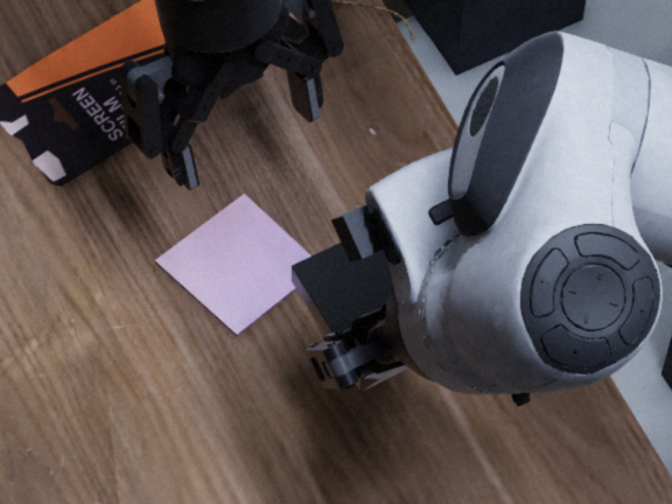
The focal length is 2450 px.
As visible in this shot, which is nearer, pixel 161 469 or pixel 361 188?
pixel 161 469

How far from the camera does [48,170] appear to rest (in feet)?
5.401

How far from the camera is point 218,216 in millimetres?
1629

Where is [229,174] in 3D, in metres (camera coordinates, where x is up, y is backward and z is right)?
(0.052, -1.650, -0.072)

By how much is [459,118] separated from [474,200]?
1.088 m

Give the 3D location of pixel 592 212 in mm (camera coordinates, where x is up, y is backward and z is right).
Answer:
(18, -1154, 121)

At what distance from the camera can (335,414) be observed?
5.113 ft

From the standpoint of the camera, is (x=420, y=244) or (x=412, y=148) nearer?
(x=420, y=244)

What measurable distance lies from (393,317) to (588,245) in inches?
8.36

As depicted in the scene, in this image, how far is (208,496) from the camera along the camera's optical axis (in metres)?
1.528

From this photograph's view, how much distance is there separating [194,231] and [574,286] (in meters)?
0.520

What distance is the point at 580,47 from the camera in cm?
120.7

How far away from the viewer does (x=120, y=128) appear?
5.452 feet

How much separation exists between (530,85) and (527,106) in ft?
0.036

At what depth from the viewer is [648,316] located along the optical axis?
115.7 cm

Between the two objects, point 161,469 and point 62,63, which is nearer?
point 161,469

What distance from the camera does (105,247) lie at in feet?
5.311

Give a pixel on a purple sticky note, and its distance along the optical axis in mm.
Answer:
(209,259), 1612 mm
